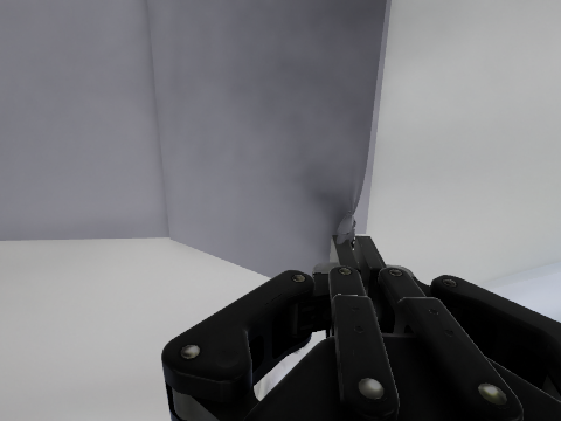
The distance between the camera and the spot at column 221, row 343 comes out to 0.09 m.
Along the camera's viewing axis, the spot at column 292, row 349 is 0.12 m out.
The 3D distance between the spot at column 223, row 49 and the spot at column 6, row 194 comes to 0.20 m.
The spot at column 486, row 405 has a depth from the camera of 0.07 m.
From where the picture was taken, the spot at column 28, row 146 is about 0.24 m away.
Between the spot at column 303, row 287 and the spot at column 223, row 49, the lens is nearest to the spot at column 303, row 287.
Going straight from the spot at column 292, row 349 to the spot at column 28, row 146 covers 0.24 m.
